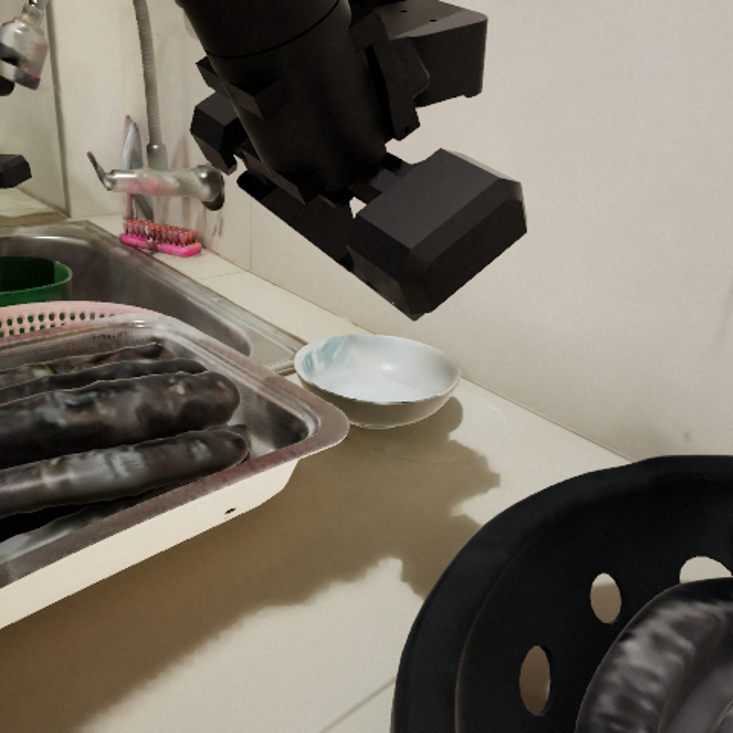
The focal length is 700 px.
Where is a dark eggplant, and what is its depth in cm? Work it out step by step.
Position in the image: (81, 469)
Endpoints: (59, 456), (68, 503)
Size in the image = √((68 - 59)² + (503 - 456)²) = 48 px
Real size ≈ 2.6 cm
Distance from the camera = focal length · real size / size in the image = 700 · 2.6 / 48 = 37.9 cm
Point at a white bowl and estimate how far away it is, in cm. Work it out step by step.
Position in the image: (326, 370)
Endpoints: (300, 381), (459, 381)
Size in the image = 459 - 300 = 159 px
Real size ≈ 12.7 cm
Distance from the camera = focal length · real size / size in the image = 700 · 12.7 / 159 = 55.9 cm
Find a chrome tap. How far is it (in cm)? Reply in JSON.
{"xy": [203, 182], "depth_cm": 88.7}
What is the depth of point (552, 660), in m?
0.280
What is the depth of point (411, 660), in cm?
23.2
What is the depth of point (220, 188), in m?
0.902
